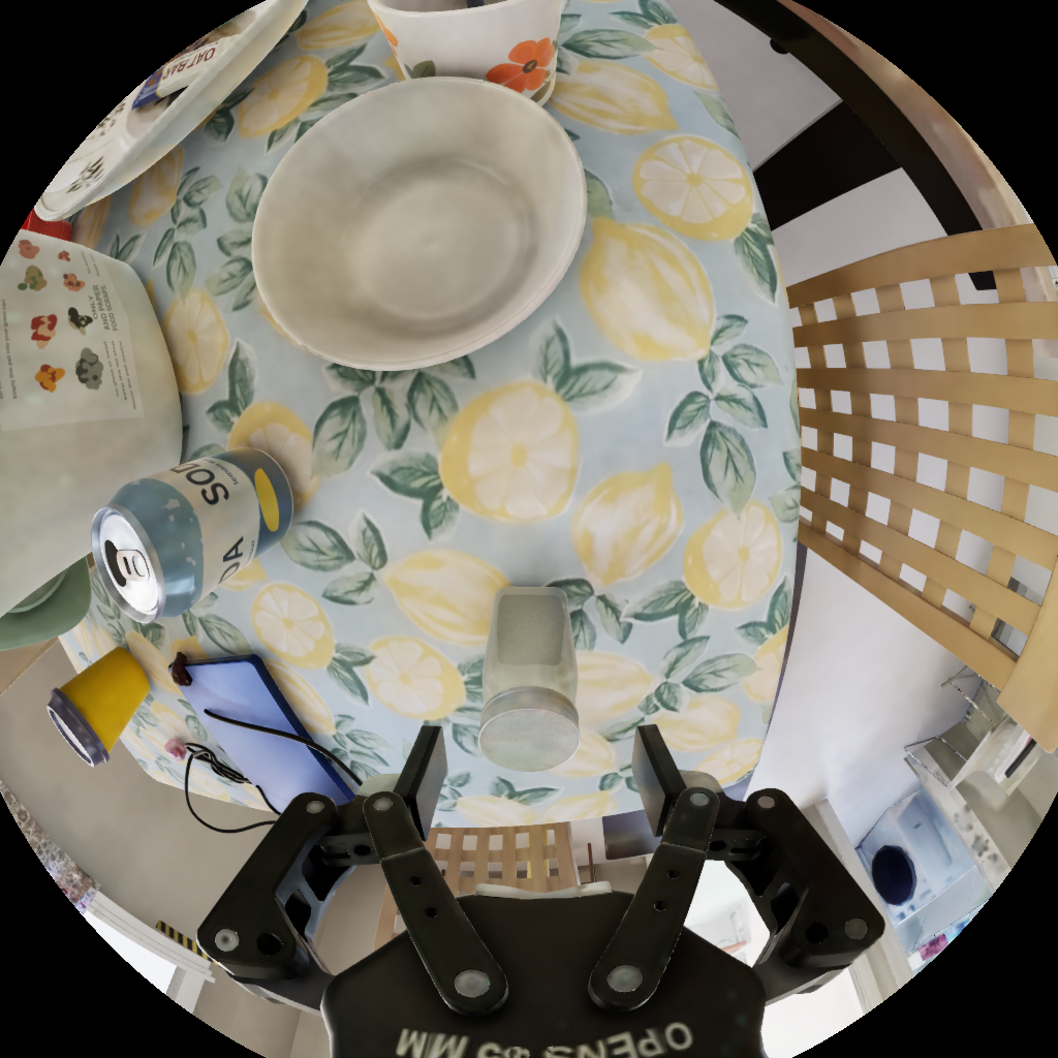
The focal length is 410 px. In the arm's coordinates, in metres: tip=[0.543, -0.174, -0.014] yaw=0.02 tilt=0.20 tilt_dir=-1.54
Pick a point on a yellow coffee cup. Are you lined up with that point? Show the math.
Yellow coffee cup: at (118, 674)
Going straight down, the gripper lands at: (537, 720)
Gap right in the image ≈ -0.427 m
Gap up in the image ≈ -0.101 m, after correcting for the viewing angle (in raw pixels, the point is above the landing spot)
Image right, in the arm's axes = (cos(yaw), sin(yaw)) = (cos(0.02), sin(0.02)) = (1.000, 0.020)
Image up, in the arm's axes = (-sin(yaw), cos(yaw)) = (-0.020, 1.000)
Move = gap right × image right + gap up × image up = -0.427 × (1.000, 0.020) + (-0.101) × (-0.020, 1.000) = (-0.425, -0.110) m
New position = tip + move = (0.543, -0.174) + (-0.425, -0.110) = (0.118, -0.284) m
Distance to move = √((-0.425)² + (-0.110)²) = 0.439 m
Lined up (within 0.02 m)? 0.439 ≥ 0.02, so no
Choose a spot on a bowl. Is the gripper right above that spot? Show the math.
Bowl: at (411, 231)
Going straight down, the gripper lands at: (537, 720)
Gap right in the image ≈ -0.064 m
Gap up in the image ≈ 0.211 m
Image right, in the arm's axes = (cos(yaw), sin(yaw)) = (cos(0.02), sin(0.02)) = (1.000, 0.020)
Image up, in the arm's axes = (-sin(yaw), cos(yaw)) = (-0.020, 1.000)
Move = gap right × image right + gap up × image up = -0.064 × (1.000, 0.020) + 0.211 × (-0.020, 1.000) = (-0.068, 0.210) m
New position = tip + move = (0.543, -0.174) + (-0.068, 0.210) = (0.475, 0.036) m
Distance to move = √((-0.068)² + 0.210²) = 0.221 m
Lined up (within 0.02 m)? 0.221 ≥ 0.02, so no
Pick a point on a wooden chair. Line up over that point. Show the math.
Wooden chair: at (939, 318)
Going straight down, the gripper lands at: (537, 720)
Gap right in the image ≈ 0.346 m
Gap up in the image ≈ 0.226 m
Image right, in the arm's axes = (cos(yaw), sin(yaw)) = (cos(0.02), sin(0.02)) = (1.000, 0.020)
Image up, in the arm's axes = (-sin(yaw), cos(yaw)) = (-0.020, 1.000)
Move = gap right × image right + gap up × image up = 0.346 × (1.000, 0.020) + 0.226 × (-0.020, 1.000) = (0.341, 0.233) m
New position = tip + move = (0.543, -0.174) + (0.341, 0.233) = (0.884, 0.059) m
Distance to move = √(0.341² + 0.233²) = 0.413 m
Lined up already (within 0.02 m)? 0.413 ≥ 0.02, so no
